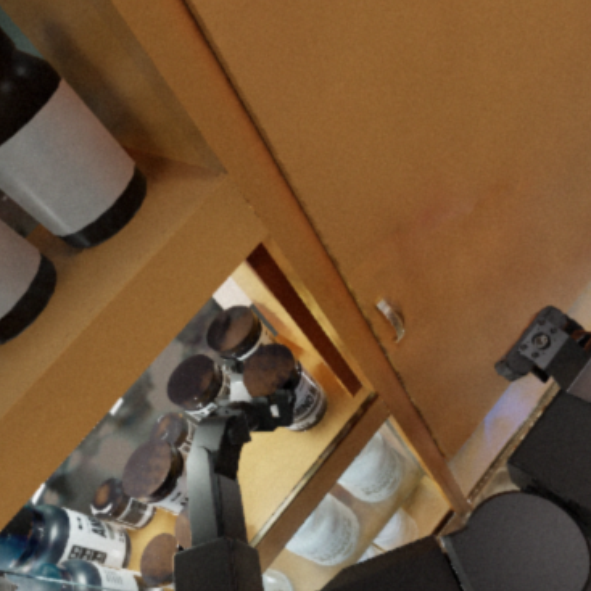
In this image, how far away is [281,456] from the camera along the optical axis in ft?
3.066

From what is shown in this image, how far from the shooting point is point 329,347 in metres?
0.843

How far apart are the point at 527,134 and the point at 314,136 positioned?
53.2 centimetres

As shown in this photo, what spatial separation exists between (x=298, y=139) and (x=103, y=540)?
0.869 m

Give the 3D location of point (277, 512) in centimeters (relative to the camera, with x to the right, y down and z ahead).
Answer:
(-3.6, 44.3, 85.1)

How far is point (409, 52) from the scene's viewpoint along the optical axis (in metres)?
0.659

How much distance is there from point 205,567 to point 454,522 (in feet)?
4.561

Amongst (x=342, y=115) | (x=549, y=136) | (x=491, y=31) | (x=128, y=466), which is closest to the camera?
(x=342, y=115)

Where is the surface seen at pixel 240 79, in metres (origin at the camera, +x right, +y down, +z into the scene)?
(-0.057, -0.216, 0.518)

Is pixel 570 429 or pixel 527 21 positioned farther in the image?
pixel 527 21

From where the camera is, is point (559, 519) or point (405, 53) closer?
point (559, 519)

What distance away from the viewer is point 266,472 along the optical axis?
0.925m

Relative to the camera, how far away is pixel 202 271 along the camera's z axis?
57.3cm

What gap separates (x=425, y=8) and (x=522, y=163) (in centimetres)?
41.6

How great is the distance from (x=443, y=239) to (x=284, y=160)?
0.400 m

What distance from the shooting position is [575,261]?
1.320 meters

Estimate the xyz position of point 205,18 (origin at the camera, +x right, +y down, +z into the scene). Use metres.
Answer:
(-0.085, -0.252, 0.479)

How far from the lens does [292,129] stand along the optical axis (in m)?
0.576

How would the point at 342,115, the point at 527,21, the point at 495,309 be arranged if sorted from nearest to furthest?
the point at 342,115, the point at 527,21, the point at 495,309

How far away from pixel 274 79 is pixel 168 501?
737 mm

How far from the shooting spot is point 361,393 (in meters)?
0.946

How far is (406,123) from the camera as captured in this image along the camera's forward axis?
0.697 metres
